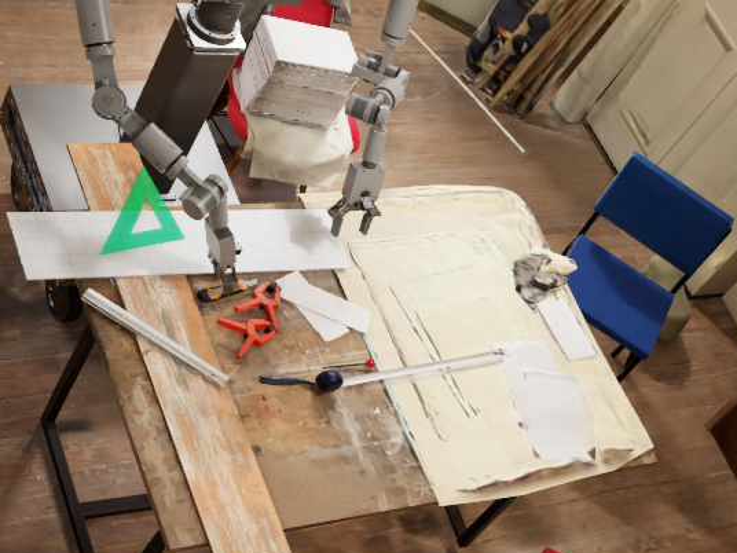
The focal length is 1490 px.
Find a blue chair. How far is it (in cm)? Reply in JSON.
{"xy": [649, 202], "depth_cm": 479.1}
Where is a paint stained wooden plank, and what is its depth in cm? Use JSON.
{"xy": [193, 406], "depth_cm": 348.9}
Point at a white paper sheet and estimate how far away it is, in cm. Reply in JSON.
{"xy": [564, 420], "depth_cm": 400.4}
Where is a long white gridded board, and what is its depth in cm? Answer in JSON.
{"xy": [63, 248], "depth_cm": 357.6}
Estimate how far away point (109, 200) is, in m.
3.740
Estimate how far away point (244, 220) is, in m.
3.905
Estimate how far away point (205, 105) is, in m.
3.933
